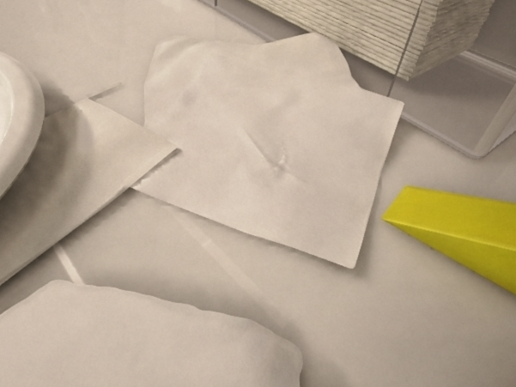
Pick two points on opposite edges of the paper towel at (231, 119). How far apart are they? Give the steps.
Real size ≈ 14.6 cm
Edge pixels: (144, 93), (382, 165)
Apparent size = √((382 - 144)² + (165 - 93)²) = 249 px
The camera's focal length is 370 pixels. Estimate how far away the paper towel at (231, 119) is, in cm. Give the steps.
Distance from the camera = focal length · real size / apparent size = 370 · 14.6 / 249 = 21.7 cm
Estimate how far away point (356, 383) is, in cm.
12.4
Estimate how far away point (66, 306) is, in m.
0.114
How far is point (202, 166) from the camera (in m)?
0.190
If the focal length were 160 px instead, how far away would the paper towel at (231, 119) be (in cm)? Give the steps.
Distance from the camera = focal length · real size / apparent size = 160 · 14.6 / 249 = 9.4 cm
